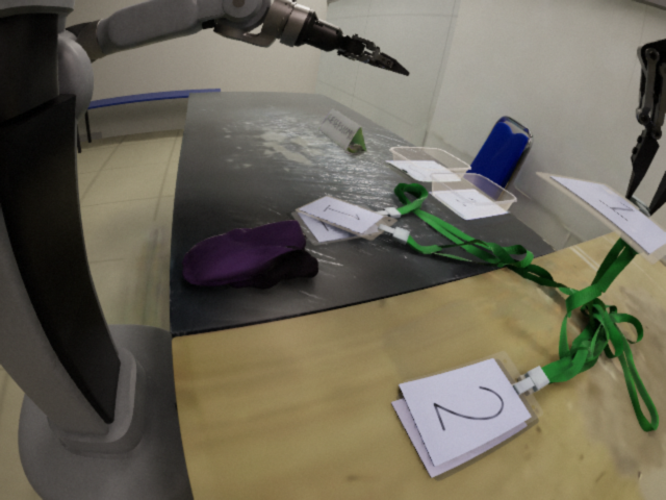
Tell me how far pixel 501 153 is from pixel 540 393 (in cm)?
102.1

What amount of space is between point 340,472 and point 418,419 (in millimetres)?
71

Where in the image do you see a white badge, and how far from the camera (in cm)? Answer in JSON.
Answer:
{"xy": [629, 228], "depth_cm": 9.9}

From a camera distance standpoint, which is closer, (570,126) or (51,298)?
(51,298)

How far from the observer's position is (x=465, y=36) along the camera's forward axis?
1175 mm

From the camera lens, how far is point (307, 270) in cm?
29.3

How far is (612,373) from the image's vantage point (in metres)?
0.245

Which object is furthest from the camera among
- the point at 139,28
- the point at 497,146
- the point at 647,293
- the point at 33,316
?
the point at 497,146

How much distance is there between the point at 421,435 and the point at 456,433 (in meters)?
0.028

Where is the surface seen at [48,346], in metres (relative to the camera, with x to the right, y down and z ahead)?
(-0.352, 0.119, 0.253)

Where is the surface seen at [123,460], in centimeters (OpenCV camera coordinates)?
(-42.9, 43.1, 42.3)

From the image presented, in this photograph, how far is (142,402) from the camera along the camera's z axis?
51.6 cm

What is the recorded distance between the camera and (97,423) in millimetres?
370

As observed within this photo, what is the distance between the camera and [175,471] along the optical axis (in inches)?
17.68

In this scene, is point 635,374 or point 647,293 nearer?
point 635,374

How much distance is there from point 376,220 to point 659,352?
524 mm

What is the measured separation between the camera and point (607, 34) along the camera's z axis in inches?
22.14

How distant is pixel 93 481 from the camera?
1.186 ft

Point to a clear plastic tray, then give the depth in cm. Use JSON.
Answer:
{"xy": [421, 164], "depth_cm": 67.2}
